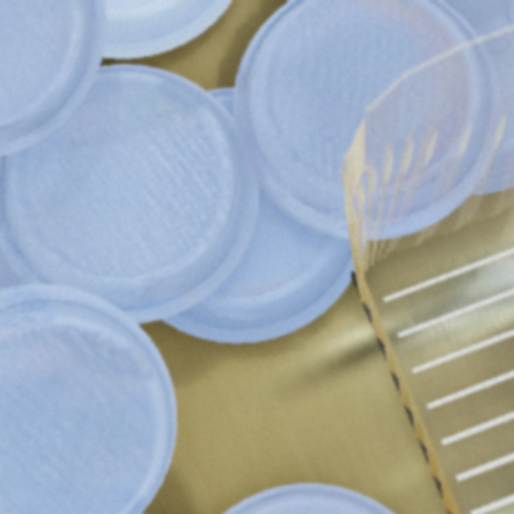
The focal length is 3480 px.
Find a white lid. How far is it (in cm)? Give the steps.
Pixel: (268, 299)
Edge pixels: (226, 342), (310, 227)
Span in the image = √((310 - 226)² + (342 - 227)²) = 142 px
Physical span ≈ 4.6 cm
Distance from the camera = focal length · physical span / span in the image = 3480 · 4.6 / 142 = 112.7 cm
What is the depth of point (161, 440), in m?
1.047
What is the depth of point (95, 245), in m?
1.077
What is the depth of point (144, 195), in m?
1.080
